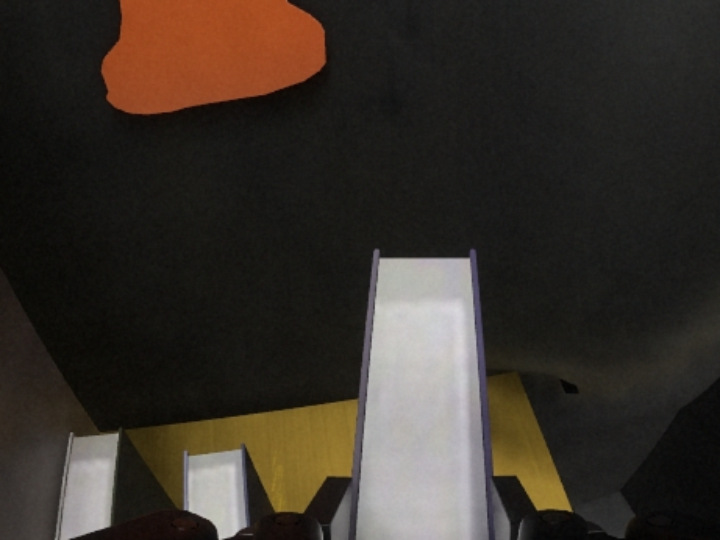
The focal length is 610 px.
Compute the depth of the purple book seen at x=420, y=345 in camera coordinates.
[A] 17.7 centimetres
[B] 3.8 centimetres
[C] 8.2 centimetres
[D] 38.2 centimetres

A

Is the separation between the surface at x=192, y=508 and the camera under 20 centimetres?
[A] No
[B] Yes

A

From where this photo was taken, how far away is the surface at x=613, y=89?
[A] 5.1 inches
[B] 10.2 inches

B

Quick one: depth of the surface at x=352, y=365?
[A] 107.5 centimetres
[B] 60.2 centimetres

B

